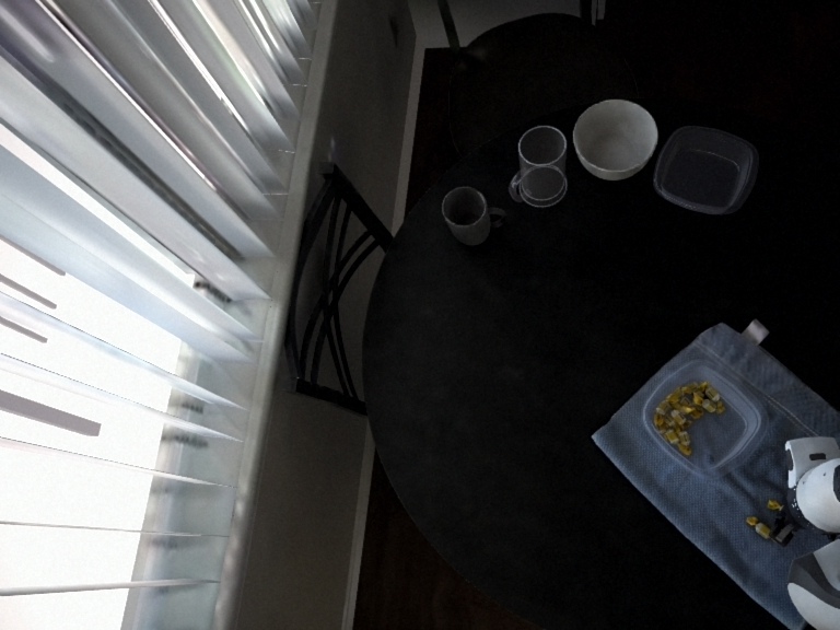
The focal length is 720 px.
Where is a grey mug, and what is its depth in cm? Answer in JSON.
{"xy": [462, 220], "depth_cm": 148.4}
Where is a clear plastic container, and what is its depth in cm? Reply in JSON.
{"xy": [737, 442], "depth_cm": 123.7}
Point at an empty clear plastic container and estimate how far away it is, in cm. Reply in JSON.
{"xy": [687, 156], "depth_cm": 144.5}
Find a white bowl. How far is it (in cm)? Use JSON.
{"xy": [604, 140], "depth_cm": 148.3}
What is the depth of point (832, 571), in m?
0.86
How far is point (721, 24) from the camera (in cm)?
238.7
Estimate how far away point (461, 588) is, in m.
1.95
